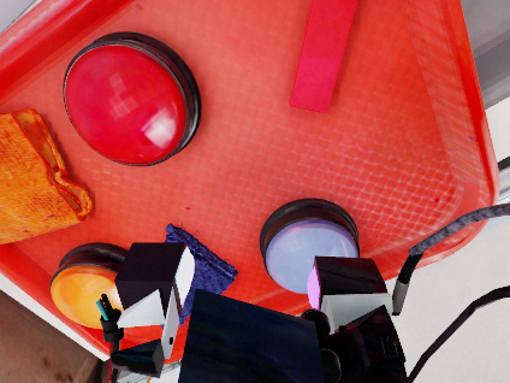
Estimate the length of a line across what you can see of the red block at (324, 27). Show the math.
True size ≈ 2.5 cm
Edges: (305, 23), (348, 34)
Size in pixels = sqrt((348 - 305)^2 + (34 - 23)^2) = 44 px
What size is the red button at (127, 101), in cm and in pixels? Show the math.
True size ≈ 7.9 cm
Edges: (79, 134), (186, 63)
Size in pixels = sqrt((186 - 79)^2 + (134 - 63)^2) = 128 px
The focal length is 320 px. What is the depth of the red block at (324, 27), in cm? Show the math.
Depth = focal length * true size / size in pixels = 320 * 2.5 / 44 = 18.2 cm
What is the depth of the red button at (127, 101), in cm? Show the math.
Depth = focal length * true size / size in pixels = 320 * 7.9 / 128 = 19.8 cm
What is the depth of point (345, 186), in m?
0.249
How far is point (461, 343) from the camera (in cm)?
36.0
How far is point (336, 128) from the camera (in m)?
0.227
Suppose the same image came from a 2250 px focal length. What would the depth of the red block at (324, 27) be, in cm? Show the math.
Depth = focal length * true size / size in pixels = 2250 * 2.5 / 44 = 127.8 cm
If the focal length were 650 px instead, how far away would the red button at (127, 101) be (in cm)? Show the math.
Depth = focal length * true size / size in pixels = 650 * 7.9 / 128 = 40.1 cm
